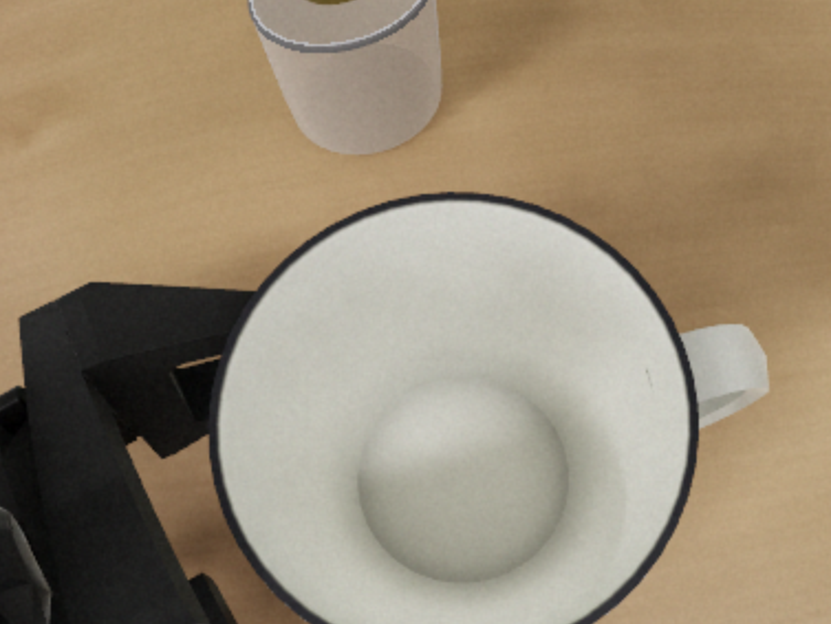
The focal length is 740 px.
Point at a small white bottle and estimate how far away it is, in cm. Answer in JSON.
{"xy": [364, 65], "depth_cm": 23.6}
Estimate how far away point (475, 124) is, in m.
0.299
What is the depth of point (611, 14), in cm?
31.4
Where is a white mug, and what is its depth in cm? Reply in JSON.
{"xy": [444, 386], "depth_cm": 20.9}
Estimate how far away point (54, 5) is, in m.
0.324
